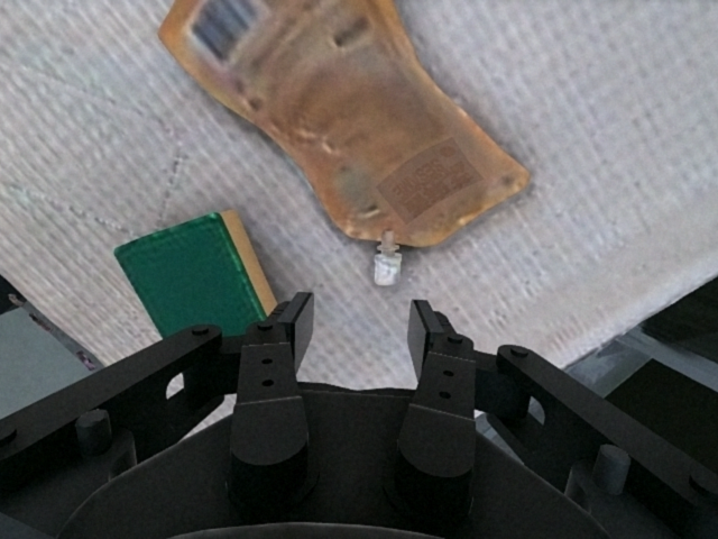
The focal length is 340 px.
Report fingertip-to-point (252, 25) range. Measure in cm.
15.1 cm

Report fingertip-to-brown pouch seen at (383, 153) range. Measure in cm.
9.6 cm

Report fingertip-to-point (267, 221) range. Measure in cm.
10.8 cm

